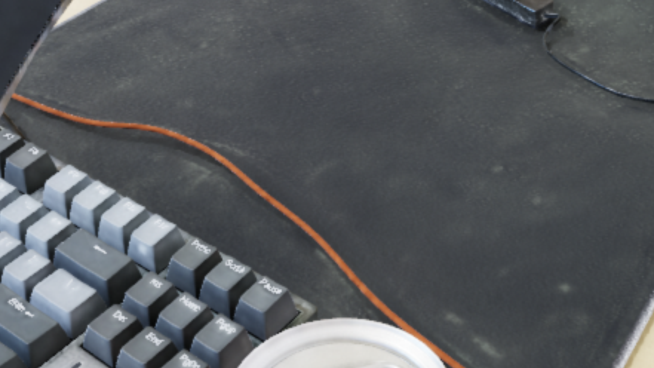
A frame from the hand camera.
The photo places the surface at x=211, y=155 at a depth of 50.1 centimeters.
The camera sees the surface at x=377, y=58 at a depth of 59.3 centimeters.
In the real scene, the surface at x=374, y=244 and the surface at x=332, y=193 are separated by 4.3 centimeters, point to point.
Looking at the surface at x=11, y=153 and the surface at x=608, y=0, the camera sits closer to the surface at x=11, y=153.
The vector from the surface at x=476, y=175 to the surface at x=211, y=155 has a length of 13.4 centimeters.
